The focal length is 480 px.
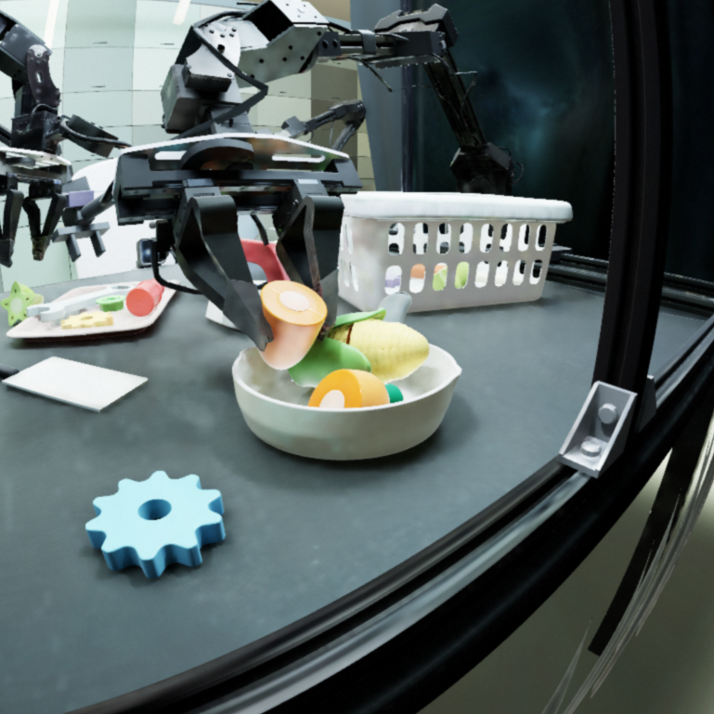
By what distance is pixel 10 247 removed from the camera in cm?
37.9

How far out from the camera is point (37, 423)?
0.761 feet

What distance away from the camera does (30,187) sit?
43.6cm

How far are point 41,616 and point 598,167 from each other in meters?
0.89

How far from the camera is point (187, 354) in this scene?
0.35 m

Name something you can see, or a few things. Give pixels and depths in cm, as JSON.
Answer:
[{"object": "white basket", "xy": [460, 209], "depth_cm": 40.6}, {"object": "light gray wrench", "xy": [63, 307], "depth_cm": 41.3}, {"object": "orange toy", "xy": [294, 313], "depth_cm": 22.7}, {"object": "white cleaver", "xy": [96, 385], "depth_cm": 27.8}, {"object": "blue gear", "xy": [185, 505], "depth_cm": 16.4}, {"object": "red toy", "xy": [145, 292], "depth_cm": 43.2}]

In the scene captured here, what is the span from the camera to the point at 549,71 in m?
0.80

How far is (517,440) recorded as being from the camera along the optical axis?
0.757 ft

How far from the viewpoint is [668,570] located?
22.04 inches

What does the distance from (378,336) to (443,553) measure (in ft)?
0.45

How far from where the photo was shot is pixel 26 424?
230 mm

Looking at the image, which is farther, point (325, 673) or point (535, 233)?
point (535, 233)

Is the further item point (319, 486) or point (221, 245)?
point (221, 245)

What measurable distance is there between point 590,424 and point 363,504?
0.330 ft

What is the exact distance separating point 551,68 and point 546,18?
0.11 metres

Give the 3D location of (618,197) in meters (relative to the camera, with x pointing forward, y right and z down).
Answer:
(0.157, 0.102, -0.061)

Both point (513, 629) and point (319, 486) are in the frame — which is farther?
point (319, 486)

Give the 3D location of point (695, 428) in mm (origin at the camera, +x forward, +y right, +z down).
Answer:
(594, 517, 116)
